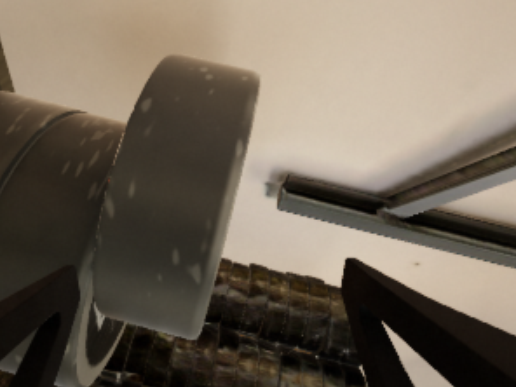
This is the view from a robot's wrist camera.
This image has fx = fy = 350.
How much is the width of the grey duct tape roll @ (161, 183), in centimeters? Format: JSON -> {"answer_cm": 4.9}
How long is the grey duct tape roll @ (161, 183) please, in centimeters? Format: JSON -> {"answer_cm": 12.5}
